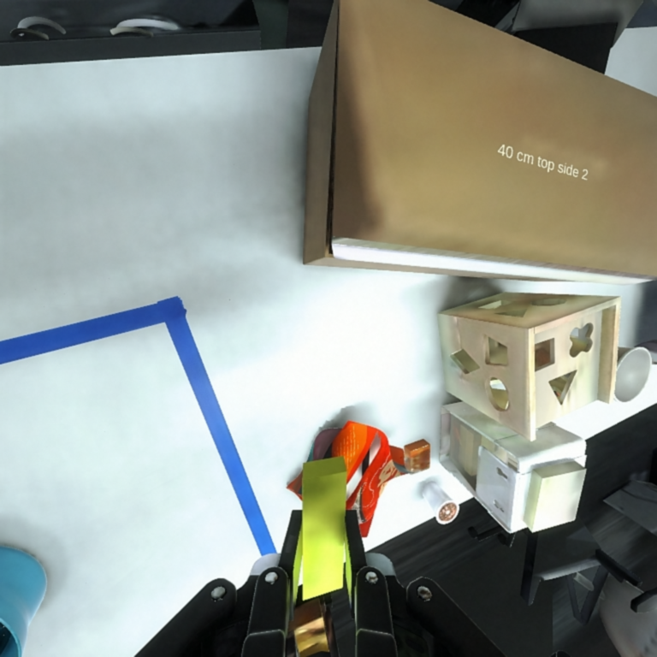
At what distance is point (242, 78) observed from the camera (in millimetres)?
264

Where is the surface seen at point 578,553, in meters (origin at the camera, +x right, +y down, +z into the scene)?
(1.272, 1.142, 1.206)

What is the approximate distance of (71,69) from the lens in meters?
0.230

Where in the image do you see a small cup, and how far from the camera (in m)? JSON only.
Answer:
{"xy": [448, 510], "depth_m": 0.409}

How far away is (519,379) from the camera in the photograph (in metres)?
0.275

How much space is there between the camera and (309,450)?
372 millimetres

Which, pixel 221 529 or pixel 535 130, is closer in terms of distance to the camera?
pixel 535 130

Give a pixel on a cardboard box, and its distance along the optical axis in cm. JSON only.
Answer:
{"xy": [401, 127], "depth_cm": 18.4}

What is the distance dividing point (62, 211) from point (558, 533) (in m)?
1.954

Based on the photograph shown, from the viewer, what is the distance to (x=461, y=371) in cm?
36.5

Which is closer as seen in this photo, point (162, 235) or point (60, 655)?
point (162, 235)

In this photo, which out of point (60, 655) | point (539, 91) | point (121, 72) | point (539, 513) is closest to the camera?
point (539, 91)

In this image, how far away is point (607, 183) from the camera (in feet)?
0.809

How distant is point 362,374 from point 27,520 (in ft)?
1.507

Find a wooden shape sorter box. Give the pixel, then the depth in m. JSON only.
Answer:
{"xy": [500, 340], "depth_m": 0.285}

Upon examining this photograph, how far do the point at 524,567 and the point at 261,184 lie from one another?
1.918m

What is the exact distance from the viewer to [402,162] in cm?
18.7

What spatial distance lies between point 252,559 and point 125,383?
0.342 meters

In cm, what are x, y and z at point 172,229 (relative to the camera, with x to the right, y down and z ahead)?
(-18.0, -11.4, 27.4)

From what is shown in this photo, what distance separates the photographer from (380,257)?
0.203 m
